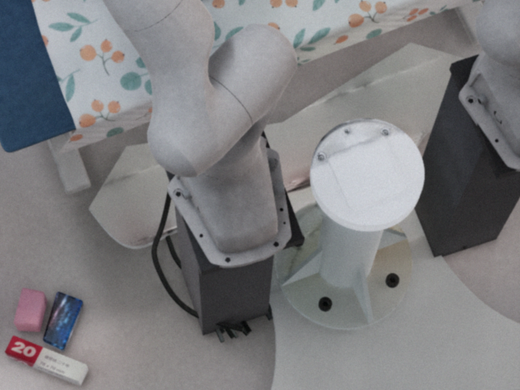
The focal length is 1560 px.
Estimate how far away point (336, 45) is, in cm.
266.7
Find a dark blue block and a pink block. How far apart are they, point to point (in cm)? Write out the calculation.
Dark blue block: pixel (57, 323), depth: about 316.6 cm
Pink block: pixel (35, 305), depth: about 313.8 cm
Gap in the image plane: about 5.8 cm
Depth gap = 316.6 - 313.8 = 2.8 cm
Distance = sqrt(gap in the image plane^2 + depth gap^2) = sqrt(5.8^2 + 2.8^2) = 6.4 cm
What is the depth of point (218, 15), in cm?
263.0
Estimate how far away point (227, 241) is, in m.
2.401
